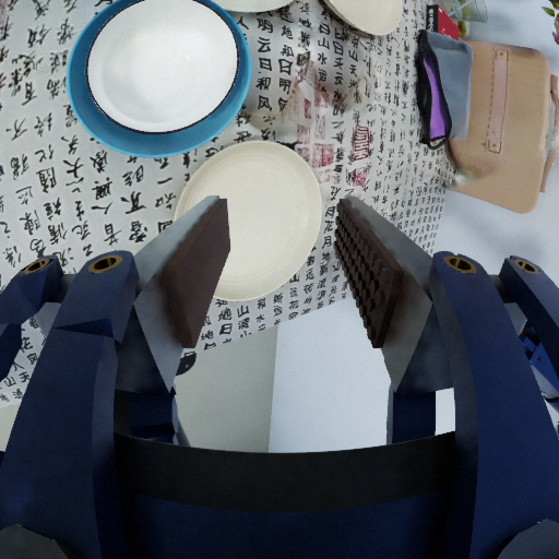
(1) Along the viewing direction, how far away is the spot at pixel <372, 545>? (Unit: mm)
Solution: 12 millimetres
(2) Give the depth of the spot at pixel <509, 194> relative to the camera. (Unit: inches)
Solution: 16.7 inches
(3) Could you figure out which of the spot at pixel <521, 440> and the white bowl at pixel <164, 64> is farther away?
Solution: The white bowl at pixel <164, 64>
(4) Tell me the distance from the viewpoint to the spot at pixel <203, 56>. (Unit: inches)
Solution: 7.0 inches
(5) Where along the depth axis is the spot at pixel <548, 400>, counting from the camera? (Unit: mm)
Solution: 179 millimetres
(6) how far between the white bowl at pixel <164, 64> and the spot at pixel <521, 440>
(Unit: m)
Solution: 0.283 metres
